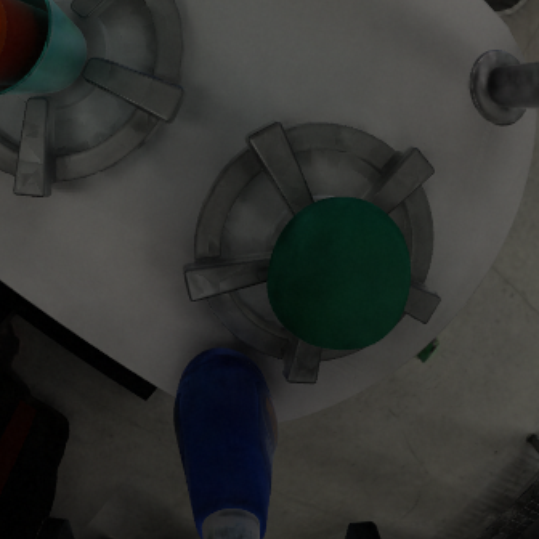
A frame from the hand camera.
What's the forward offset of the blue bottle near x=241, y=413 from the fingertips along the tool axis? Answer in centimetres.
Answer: Something like 8.5 cm.
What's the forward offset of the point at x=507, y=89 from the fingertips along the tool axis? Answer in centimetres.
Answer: Something like 12.5 cm.
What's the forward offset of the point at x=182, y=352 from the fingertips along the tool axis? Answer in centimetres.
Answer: Something like 14.8 cm.
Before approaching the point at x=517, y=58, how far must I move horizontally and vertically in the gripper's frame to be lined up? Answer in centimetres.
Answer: The sideways and vertical offset from the gripper's axis to the point at x=517, y=58 is 17.8 cm to the right and 15.9 cm up.
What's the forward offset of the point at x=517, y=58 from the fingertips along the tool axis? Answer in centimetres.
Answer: Something like 14.9 cm.
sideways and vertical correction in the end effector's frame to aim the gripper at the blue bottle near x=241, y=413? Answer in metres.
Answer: It's 0.012 m to the right and 0.018 m down in the gripper's frame.
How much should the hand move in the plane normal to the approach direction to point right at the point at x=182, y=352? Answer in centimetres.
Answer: The sideways and vertical offset from the gripper's axis to the point at x=182, y=352 is 2.0 cm to the left and 1.8 cm down.
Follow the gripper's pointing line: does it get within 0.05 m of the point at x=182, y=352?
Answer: yes
